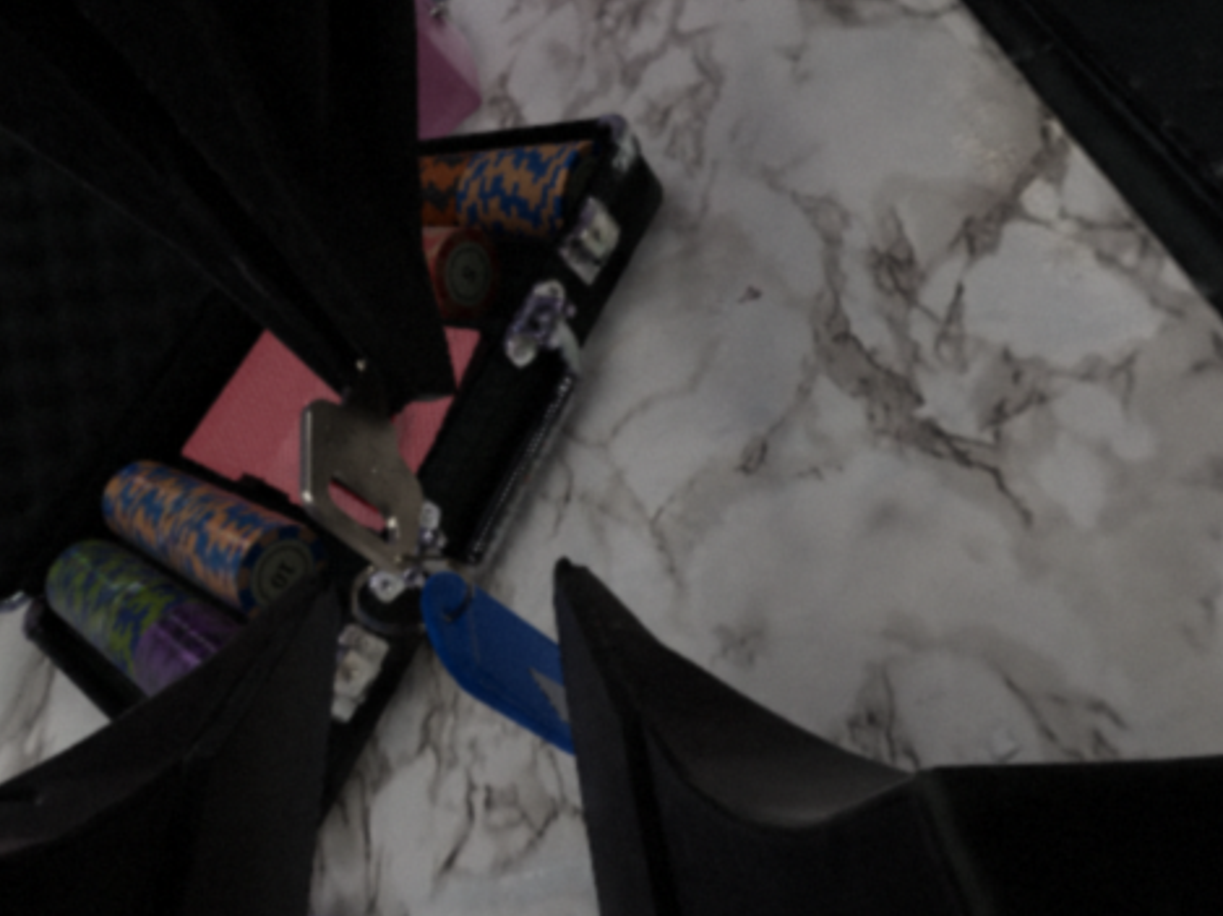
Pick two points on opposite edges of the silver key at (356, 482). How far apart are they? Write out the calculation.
Real size: about 2.7 cm
Opposite edges: (328, 399), (388, 573)
Size in pixels = sqrt((388 - 328)^2 + (573 - 399)^2) = 184 px
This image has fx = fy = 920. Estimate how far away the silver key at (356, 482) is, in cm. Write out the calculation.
Depth = focal length * real size / size in pixels = 920 * 2.7 / 184 = 13.5 cm
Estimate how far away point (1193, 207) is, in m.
0.268
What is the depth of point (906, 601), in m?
0.239
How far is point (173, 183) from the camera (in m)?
0.132
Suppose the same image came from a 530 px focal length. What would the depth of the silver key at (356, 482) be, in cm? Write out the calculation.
Depth = focal length * real size / size in pixels = 530 * 2.7 / 184 = 7.8 cm
